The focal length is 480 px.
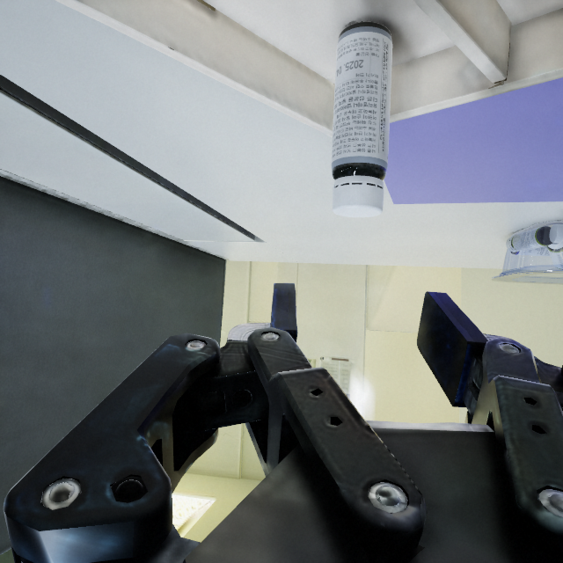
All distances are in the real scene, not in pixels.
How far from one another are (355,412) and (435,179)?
1.204ft

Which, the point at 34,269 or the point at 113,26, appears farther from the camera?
the point at 34,269

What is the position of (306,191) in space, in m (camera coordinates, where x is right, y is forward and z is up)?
(0.025, 0.483, 0.091)

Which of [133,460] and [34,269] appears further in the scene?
[34,269]

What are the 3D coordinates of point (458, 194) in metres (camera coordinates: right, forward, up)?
(0.170, 0.460, 0.083)

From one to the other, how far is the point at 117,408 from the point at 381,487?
0.051m

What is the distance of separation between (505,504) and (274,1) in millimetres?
188

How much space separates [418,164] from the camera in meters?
0.376

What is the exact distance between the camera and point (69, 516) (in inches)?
2.69

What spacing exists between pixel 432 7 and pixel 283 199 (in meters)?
0.374

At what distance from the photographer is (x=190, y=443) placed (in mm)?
116

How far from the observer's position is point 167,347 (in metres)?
0.113

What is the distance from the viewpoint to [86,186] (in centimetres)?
52.0

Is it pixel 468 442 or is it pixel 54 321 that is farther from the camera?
pixel 54 321

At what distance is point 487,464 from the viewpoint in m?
0.086

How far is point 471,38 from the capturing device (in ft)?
0.548

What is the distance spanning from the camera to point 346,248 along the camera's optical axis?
0.869m
